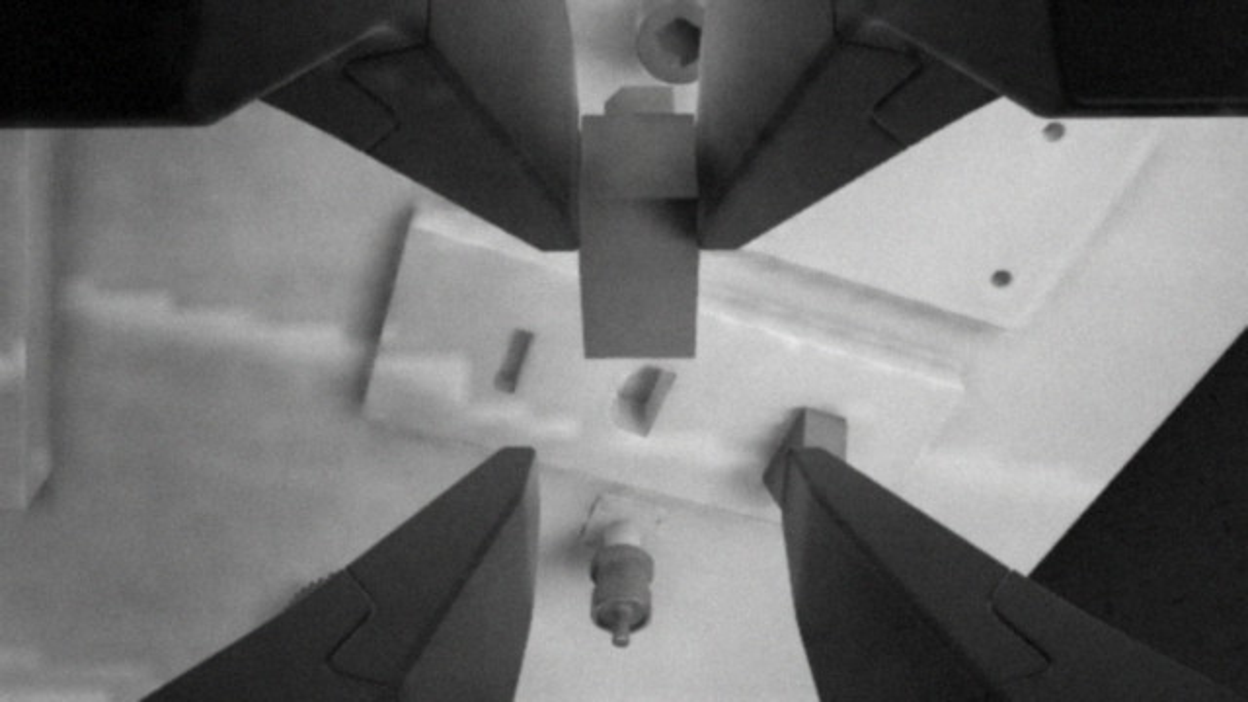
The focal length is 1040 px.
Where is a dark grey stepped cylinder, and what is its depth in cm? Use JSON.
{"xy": [615, 572], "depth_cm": 23.2}
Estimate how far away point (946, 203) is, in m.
0.188
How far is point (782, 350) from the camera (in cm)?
20.8
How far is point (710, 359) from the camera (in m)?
0.210
